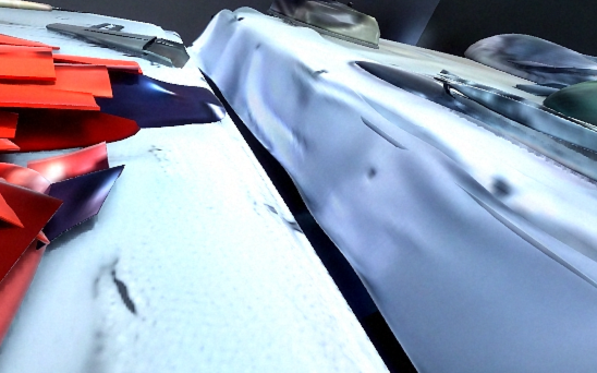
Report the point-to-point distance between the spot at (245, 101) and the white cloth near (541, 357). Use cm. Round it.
34 cm
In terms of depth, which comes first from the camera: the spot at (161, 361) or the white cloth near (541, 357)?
the spot at (161, 361)
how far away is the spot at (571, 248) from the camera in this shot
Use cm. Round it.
17 cm
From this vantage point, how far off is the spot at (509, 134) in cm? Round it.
23 cm
